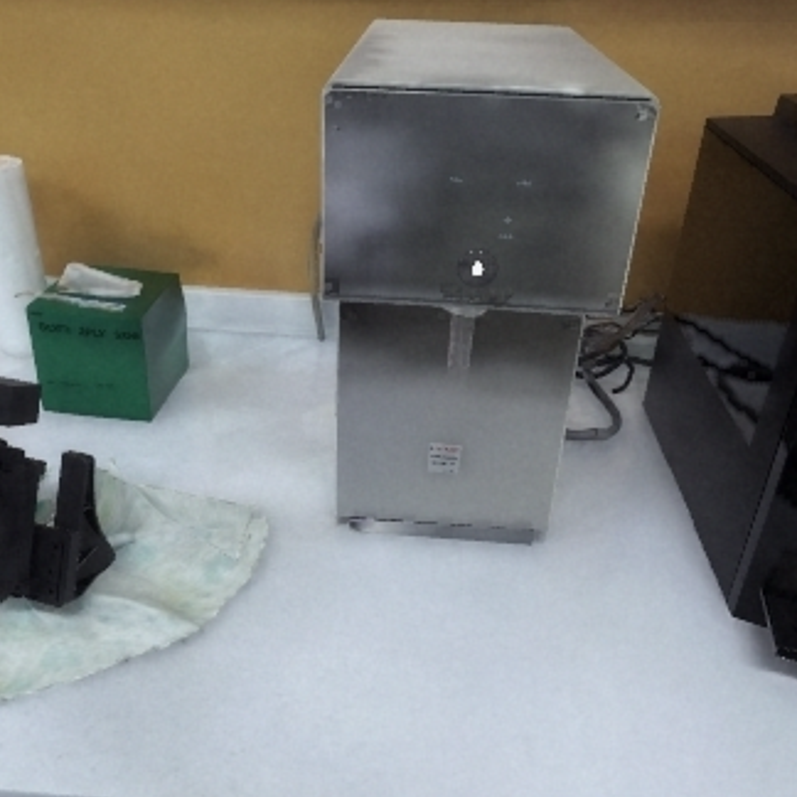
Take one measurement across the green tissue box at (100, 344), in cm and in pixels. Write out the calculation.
Physical size ≈ 15.5 cm
Endpoints: (32, 344), (186, 344)
Size in pixels = 186 - 32 = 154 px
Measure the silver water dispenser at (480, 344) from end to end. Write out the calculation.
Physical size ≈ 40.5 cm
Endpoints: (473, 540), (493, 24)
Size in pixels = sqrt((493 - 473)^2 + (540 - 24)^2) = 516 px
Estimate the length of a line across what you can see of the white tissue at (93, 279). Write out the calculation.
Physical size ≈ 7.9 cm
Endpoints: (61, 276), (142, 285)
Size in pixels = sqrt((142 - 61)^2 + (285 - 276)^2) = 81 px
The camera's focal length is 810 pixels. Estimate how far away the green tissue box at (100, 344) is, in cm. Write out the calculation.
Depth = focal length * physical size / size in pixels = 810 * 15.5 / 154 = 81.5 cm
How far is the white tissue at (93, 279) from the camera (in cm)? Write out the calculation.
Depth = focal length * physical size / size in pixels = 810 * 7.9 / 81 = 79.0 cm
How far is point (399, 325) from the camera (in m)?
0.592
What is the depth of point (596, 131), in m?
0.431
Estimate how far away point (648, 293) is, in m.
0.978
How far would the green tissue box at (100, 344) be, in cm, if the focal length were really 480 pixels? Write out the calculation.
Depth = focal length * physical size / size in pixels = 480 * 15.5 / 154 = 48.3 cm
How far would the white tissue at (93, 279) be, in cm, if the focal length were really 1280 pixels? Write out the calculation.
Depth = focal length * physical size / size in pixels = 1280 * 7.9 / 81 = 124.8 cm
